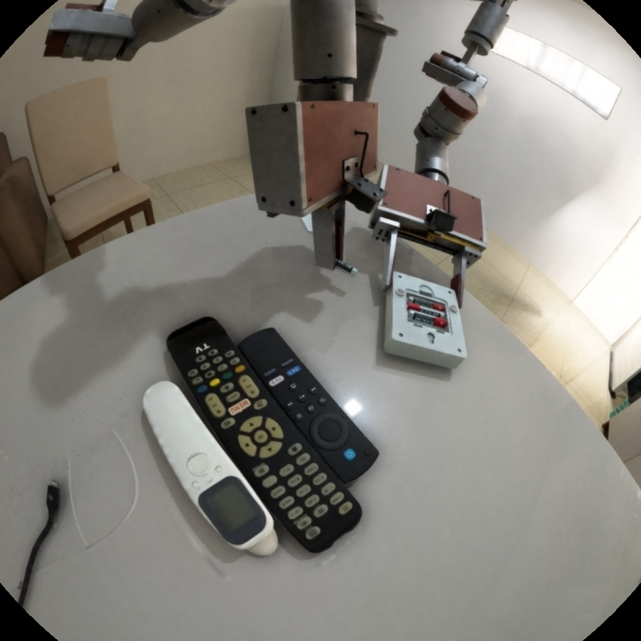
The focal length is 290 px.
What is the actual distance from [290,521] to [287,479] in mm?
29

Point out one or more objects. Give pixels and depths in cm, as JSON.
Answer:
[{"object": "black cable", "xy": [54, 489], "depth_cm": 12.1}, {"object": "small black remote", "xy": [347, 445], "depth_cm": 19.1}, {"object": "large black remote", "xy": [242, 419], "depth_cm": 18.8}, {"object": "white thermometer", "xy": [203, 487], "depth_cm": 14.2}]

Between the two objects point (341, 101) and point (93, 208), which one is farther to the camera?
point (93, 208)

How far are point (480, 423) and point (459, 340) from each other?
0.09 metres

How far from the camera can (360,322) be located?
0.29m

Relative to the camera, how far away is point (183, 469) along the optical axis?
0.15 meters

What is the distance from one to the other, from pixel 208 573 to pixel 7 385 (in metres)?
0.27

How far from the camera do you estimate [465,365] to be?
280 millimetres

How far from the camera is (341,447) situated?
189 mm

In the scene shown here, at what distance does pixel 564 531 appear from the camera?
0.16 m

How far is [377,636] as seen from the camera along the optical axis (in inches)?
4.29

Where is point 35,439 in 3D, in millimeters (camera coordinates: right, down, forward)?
(-248, 104, 143)

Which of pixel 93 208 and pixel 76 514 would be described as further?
pixel 93 208

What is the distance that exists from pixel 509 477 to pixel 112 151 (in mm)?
1745

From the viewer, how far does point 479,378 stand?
0.27 m

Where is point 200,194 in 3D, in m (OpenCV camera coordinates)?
(-0.895, -0.942, 1.860)

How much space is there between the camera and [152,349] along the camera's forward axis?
22.8 centimetres

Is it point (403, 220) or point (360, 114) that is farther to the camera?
point (403, 220)
